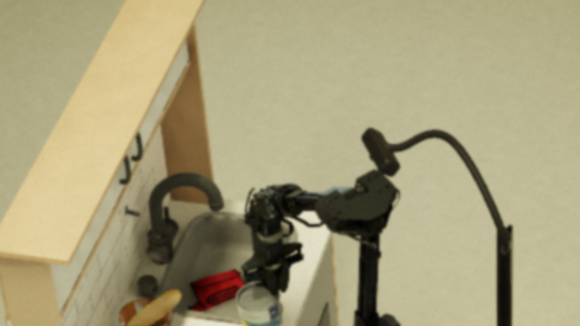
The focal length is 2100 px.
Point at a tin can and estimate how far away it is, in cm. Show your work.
Pixel: (275, 312)
Edges: (239, 316), (280, 310)
Size in pixels = sqrt((280 - 239)**2 + (316 - 310)**2) = 41 px
Physical size ~ 6.0 cm
Depth = focal length * physical size / size in pixels = 2100 * 6.0 / 41 = 307.3 cm
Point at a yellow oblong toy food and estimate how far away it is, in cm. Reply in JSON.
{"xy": [159, 310], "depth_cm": 317.2}
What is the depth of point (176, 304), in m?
3.182
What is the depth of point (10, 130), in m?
4.696
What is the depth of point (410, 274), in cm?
428.2
